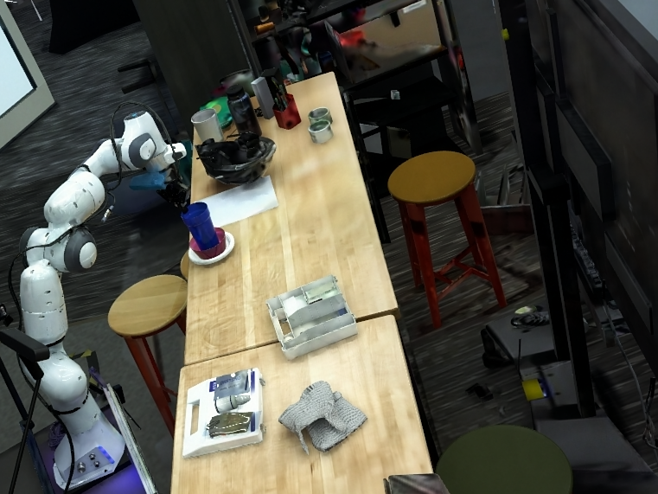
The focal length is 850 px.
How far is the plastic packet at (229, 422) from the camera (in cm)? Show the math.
Actual size ≈ 14.2 cm
Endpoints: (204, 426), (260, 419)
Size in pixels = √((260 - 204)² + (426 - 419)²) = 56 px
Depth = focal length · actual size / size in pixels = 850 · 14.2 / 56 = 215.5 cm
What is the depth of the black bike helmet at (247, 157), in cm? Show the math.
Actual size ≈ 25.2 cm
Endpoints: (203, 165), (273, 153)
Size in pixels = √((273 - 203)² + (165 - 153)²) = 71 px
Depth = focal length · actual size / size in pixels = 850 · 25.2 / 71 = 301.7 cm
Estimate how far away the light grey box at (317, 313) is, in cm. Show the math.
Actual size ≈ 20.4 cm
Endpoints: (275, 330), (346, 302)
Size in pixels = √((346 - 275)² + (330 - 302)²) = 76 px
Depth = focal length · actual size / size in pixels = 850 · 20.4 / 76 = 228.2 cm
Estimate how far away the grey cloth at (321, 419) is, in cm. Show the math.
Actual size ≈ 14.0 cm
Endpoints: (300, 398), (342, 440)
Size in pixels = √((342 - 300)² + (440 - 398)²) = 59 px
Depth = focal length · actual size / size in pixels = 850 · 14.0 / 59 = 201.7 cm
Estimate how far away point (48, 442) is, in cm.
260.3
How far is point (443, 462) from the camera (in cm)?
217.9
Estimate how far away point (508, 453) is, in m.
2.133
